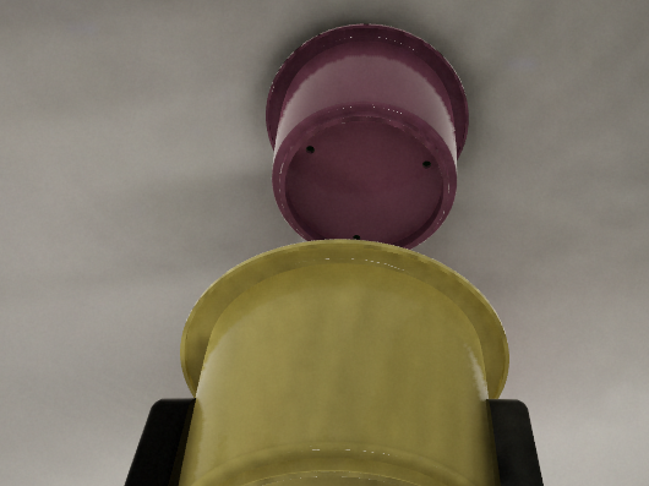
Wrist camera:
**How far ahead, along the approach direction, is the purple stacking cup seen at (402,102) from the gripper fingers (centimetres)?**
7.3

**In this wrist-cam shot, is the purple stacking cup seen at (402,102) on the left or the right side of the fingers?**
right

